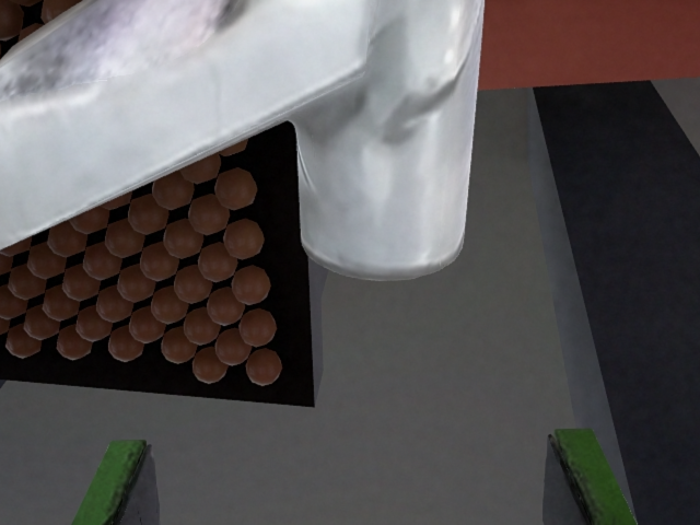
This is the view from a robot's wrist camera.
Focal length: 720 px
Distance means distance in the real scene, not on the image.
Input: how far away is the point at column 667, row 432 from the point at column 305, row 331
Output: 8.5 inches
Input: Give the depth of the brown bead mat at column 49, row 261 relative to the camera.
Output: 13.6 inches
Input: distance camera the point at column 440, row 264
Output: 9.1 inches
Input: Which one is less deep in the scene, the point at column 305, row 331 or the point at column 553, row 11?
Output: The point at column 305, row 331
Input: dist the brown bead mat at column 49, row 261 to the point at column 440, row 264?
Output: 8.1 inches
